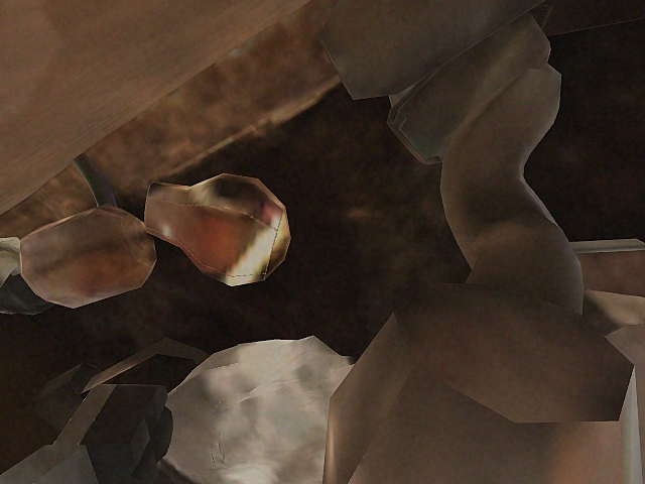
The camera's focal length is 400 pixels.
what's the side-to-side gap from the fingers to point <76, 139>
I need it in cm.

Relative to the jaws, the side-to-side position of point <76, 139> is 6.6cm to the left.

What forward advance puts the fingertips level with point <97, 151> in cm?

The along-axis distance from the fingertips to point <97, 151> works out to 7.3cm.

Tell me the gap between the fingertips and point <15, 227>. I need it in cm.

Distance from the claw tips to point <15, 227> is estimated at 18.5cm.

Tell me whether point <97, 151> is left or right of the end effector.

The side of the gripper that point <97, 151> is on is the left.

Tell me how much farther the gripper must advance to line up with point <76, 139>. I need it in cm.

Along the tool axis, point <76, 139> sits beyond the tool tip by 3.9cm.

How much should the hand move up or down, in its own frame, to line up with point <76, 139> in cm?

In end-effector coordinates, the vertical delta from the gripper's pointing axis to point <76, 139> is 5.4cm up.

